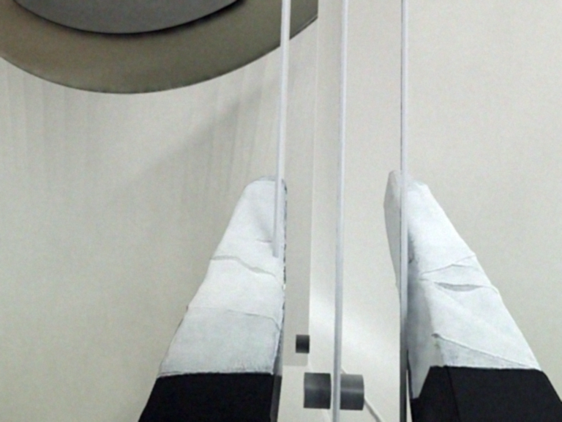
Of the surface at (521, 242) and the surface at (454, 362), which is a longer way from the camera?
the surface at (521, 242)

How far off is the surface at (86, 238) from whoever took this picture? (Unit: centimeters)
29.5 centimetres

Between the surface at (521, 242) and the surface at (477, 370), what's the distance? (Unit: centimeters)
20.4 centimetres

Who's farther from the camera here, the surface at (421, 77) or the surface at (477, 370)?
the surface at (421, 77)

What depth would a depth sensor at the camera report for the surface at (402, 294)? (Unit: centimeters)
8.9 centimetres

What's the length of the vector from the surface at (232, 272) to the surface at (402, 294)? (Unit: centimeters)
2.8 centimetres

